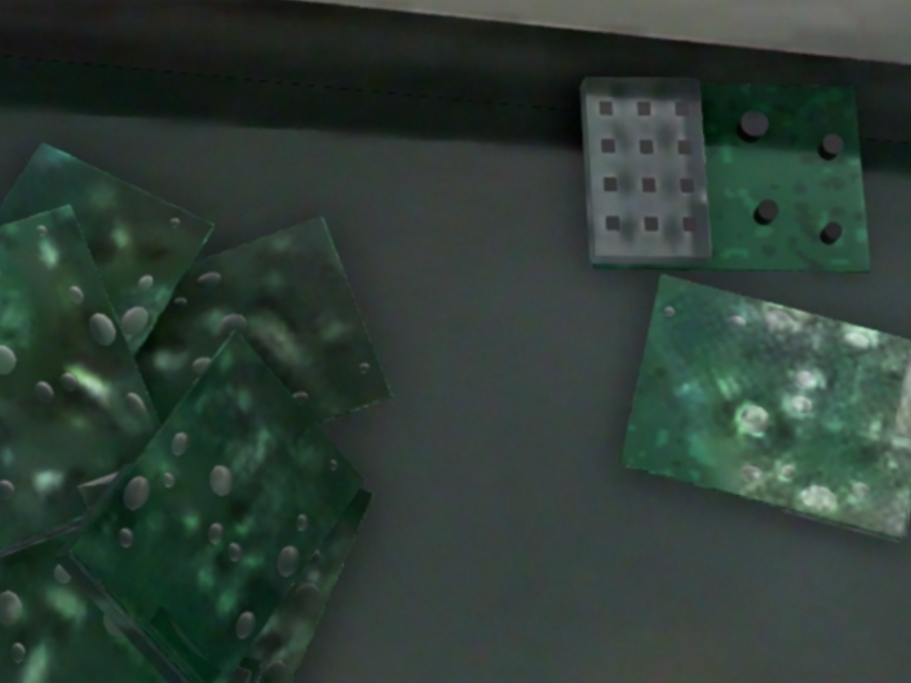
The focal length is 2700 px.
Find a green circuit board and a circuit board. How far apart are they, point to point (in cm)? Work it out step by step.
Green circuit board: pixel (216, 481), depth: about 69.0 cm
Circuit board: pixel (699, 401), depth: about 73.8 cm
Offset across the image: about 13.5 cm
Depth offset = 73.8 - 69.0 = 4.8 cm
Distance = sqrt(offset across the image^2 + depth offset^2) = sqrt(13.5^2 + 4.8^2) = 14.3 cm
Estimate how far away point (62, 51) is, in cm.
77.5
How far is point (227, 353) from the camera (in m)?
0.699
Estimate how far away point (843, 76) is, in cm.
78.0
